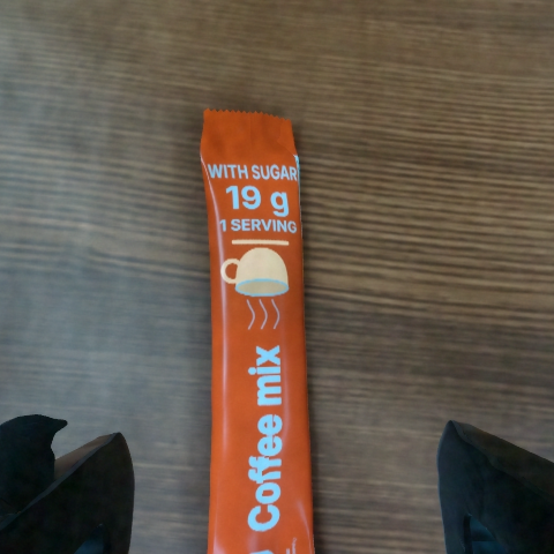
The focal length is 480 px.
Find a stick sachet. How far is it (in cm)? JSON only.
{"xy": [253, 456], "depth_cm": 13.2}
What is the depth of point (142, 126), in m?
0.160
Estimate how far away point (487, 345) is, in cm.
14.8
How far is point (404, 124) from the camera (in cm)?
16.0
